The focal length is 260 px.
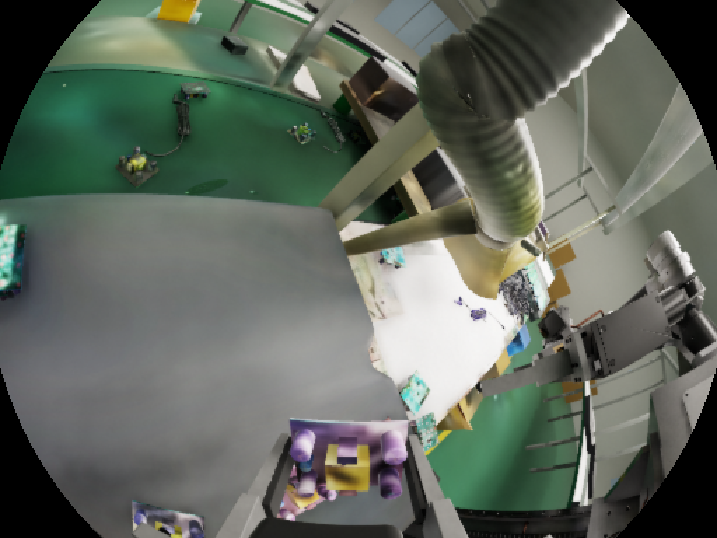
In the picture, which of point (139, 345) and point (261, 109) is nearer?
point (139, 345)

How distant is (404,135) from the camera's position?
22.4 cm

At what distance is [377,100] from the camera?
507 millimetres

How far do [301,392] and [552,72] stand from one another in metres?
0.278

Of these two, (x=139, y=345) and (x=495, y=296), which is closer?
(x=139, y=345)

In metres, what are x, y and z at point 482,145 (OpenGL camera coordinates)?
(0.079, 0.079, -0.136)

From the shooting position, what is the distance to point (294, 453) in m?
0.082

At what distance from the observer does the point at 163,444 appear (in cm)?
10.5

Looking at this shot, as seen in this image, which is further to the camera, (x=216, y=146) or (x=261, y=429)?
(x=216, y=146)

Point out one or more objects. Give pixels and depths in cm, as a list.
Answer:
- circuit board (359, 456): 8.9 cm
- beige fume duct (458, 74): 10.3 cm
- dark box (390, 86): 47.3 cm

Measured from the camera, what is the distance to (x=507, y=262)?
31.0 cm

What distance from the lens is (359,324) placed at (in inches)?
10.21

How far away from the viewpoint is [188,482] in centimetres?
10.1

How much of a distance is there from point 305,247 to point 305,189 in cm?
17.6

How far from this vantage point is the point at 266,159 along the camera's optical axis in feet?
1.215

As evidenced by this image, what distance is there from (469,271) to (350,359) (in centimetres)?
21.9

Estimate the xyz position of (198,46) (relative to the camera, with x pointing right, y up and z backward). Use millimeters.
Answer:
(-404, 559, -378)

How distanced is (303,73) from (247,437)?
2.629 ft
